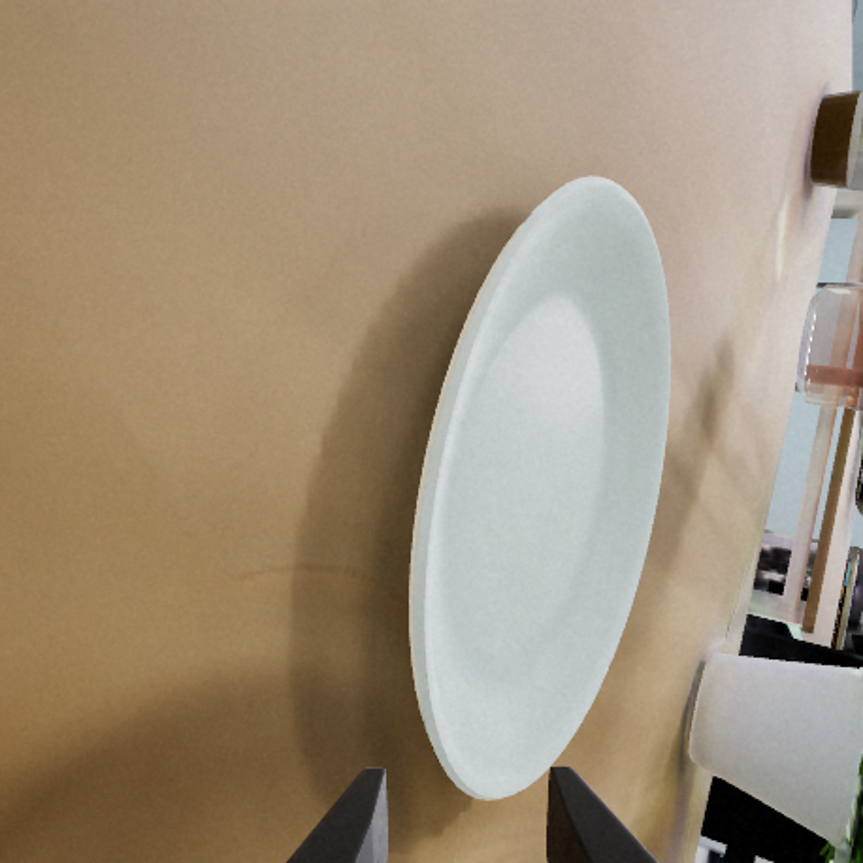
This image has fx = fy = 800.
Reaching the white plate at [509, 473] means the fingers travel 1.1 cm right, 1.4 cm up and 9.3 cm forward.
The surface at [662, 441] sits 17.7 cm from the gripper's fingertips.
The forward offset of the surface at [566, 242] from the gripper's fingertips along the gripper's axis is 10.2 cm.
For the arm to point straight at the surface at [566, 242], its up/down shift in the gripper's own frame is 6.8 cm up.
